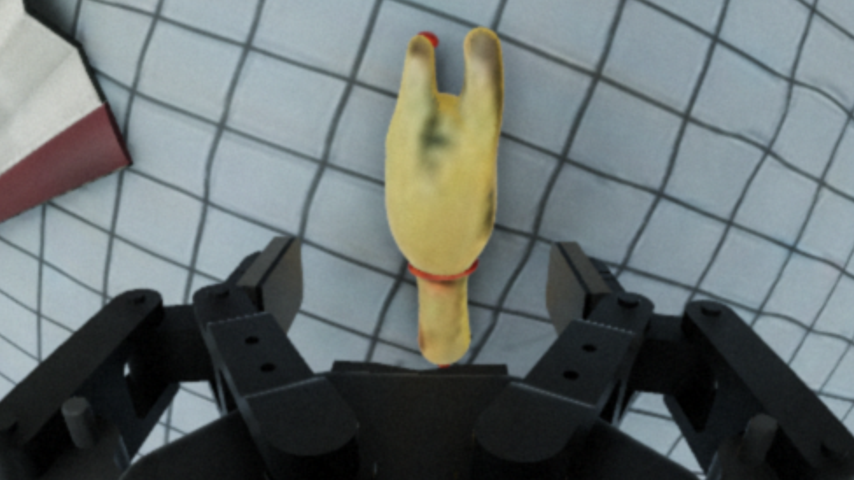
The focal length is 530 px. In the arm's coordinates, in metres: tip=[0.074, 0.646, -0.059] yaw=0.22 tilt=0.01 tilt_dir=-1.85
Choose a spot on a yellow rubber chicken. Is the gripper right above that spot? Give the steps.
Yellow rubber chicken: at (424, 226)
Going straight down, the gripper lands at: (426, 229)
Gap right in the picture: about -0.001 m
Gap up in the picture: about 0.000 m
Picture right, in the arm's axes = (cos(yaw), sin(yaw)) = (cos(0.22), sin(0.22)) = (0.976, 0.218)
Picture up, in the arm's axes = (-sin(yaw), cos(yaw)) = (-0.218, 0.976)
Move = gap right * picture right + gap up * picture up = -0.001 * (0.976, 0.218) + 0.000 * (-0.218, 0.976) = (-0.001, 0.000) m
New position = tip + move = (0.074, 0.646) + (-0.001, 0.000) = (0.073, 0.646) m
Length of the move = sqrt((-0.001)^2 + 0.000^2) = 0.001 m
Lined up (within 0.02 m)? 0.001 < 0.02, so yes
